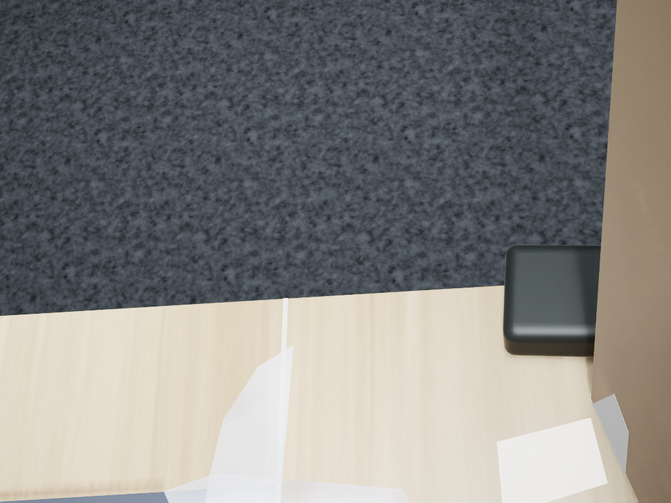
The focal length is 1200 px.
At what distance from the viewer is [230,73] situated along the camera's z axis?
5.168ft

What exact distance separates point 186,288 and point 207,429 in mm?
896

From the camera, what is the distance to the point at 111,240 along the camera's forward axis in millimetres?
1470

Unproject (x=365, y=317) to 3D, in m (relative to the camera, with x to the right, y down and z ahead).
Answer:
(0.014, 0.030, 0.546)

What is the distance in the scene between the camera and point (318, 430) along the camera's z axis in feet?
1.713

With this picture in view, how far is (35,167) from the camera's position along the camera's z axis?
154.6cm

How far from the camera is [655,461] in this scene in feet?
1.403

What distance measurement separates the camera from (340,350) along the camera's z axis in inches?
21.27

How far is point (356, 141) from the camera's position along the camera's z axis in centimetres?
148.8

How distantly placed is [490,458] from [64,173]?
112.5 centimetres

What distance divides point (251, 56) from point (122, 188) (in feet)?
0.816

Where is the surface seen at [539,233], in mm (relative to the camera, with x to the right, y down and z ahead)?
(235, -21, 1382)

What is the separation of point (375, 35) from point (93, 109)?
1.257 feet

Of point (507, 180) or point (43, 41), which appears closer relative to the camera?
point (507, 180)

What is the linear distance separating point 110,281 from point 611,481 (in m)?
1.024

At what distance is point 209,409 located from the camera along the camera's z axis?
0.535 m

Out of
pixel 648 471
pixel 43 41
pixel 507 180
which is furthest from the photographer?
pixel 43 41

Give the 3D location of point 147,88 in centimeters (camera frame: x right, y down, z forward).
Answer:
(-24.8, -21.5, 158.4)

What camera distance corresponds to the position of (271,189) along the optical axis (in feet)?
4.826

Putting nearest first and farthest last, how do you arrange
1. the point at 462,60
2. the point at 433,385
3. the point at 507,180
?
the point at 433,385
the point at 507,180
the point at 462,60

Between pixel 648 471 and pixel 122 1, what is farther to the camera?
pixel 122 1

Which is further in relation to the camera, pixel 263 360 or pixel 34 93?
pixel 34 93

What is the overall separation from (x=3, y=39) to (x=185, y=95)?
29.8 cm
